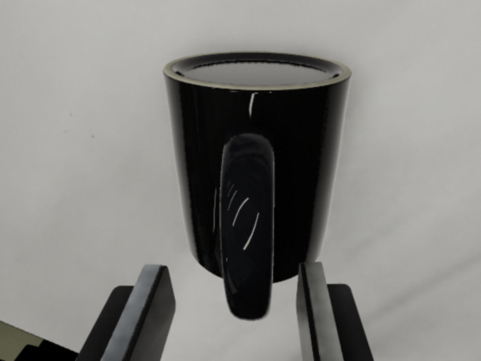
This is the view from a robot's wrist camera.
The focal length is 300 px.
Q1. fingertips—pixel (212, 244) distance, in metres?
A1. I'd put it at 0.049 m.

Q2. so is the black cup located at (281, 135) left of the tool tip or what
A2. No

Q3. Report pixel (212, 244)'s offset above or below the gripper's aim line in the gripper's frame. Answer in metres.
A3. In gripper coordinates, the vertical correction needed to align with pixel (212, 244) is 0.023 m down.

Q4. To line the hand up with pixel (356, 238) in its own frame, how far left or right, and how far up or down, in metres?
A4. It's 0.084 m to the right and 0.084 m down.

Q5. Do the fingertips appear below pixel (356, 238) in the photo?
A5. Yes.

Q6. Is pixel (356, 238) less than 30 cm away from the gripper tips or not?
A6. Yes

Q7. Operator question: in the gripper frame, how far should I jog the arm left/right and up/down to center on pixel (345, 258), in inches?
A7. Aligning the claw with pixel (345, 258) in the gripper frame takes 3.1 in to the right and 4.2 in down.

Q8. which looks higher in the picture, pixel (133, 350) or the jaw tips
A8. In the picture, the jaw tips appear higher than pixel (133, 350).

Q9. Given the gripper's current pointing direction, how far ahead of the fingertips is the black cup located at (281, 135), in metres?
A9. About 0.036 m, forward only.

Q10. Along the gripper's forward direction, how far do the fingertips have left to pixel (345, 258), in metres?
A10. Still 0.113 m.

